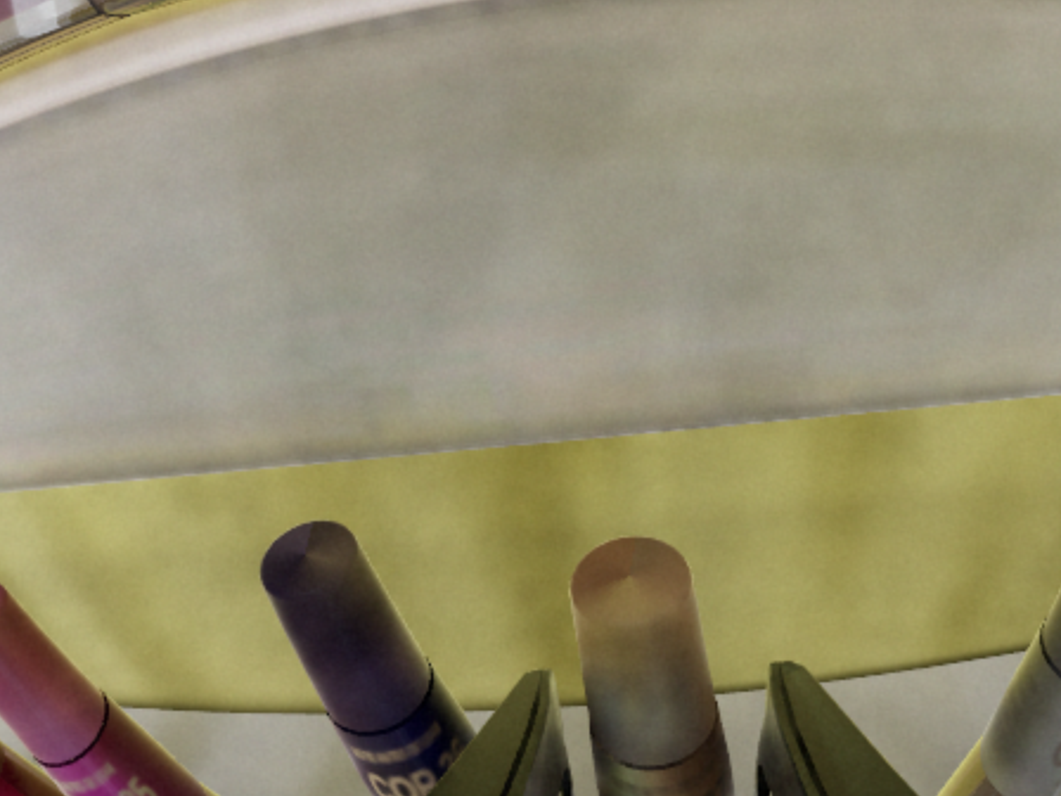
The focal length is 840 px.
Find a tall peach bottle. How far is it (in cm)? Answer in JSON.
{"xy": [633, 612], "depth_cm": 6.7}
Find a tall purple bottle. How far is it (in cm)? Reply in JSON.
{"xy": [418, 742], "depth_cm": 8.7}
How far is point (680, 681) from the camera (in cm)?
7.2
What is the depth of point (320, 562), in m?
0.074
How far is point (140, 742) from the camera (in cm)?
9.1
